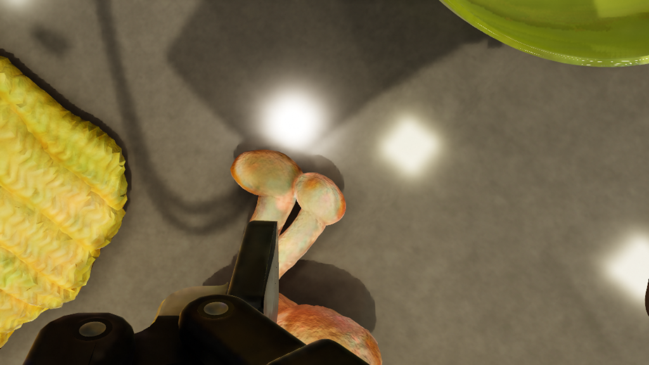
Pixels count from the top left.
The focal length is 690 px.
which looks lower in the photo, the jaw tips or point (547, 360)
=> Point (547, 360).
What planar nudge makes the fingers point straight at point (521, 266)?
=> Right 7.4 cm and down 10.2 cm.
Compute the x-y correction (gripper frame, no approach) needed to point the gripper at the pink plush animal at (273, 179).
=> Left 5.7 cm and down 4.1 cm.
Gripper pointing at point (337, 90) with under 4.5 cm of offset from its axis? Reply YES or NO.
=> YES.
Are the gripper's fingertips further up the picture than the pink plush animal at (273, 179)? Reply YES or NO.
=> NO.
